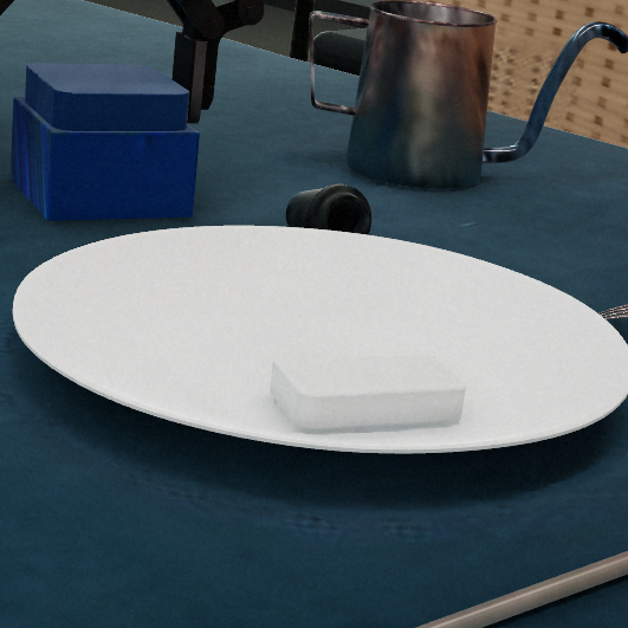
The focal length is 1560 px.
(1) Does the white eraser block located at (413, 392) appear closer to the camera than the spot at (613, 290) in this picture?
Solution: Yep
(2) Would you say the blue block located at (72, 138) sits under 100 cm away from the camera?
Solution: Yep
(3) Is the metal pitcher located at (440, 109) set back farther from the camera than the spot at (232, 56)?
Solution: Nope
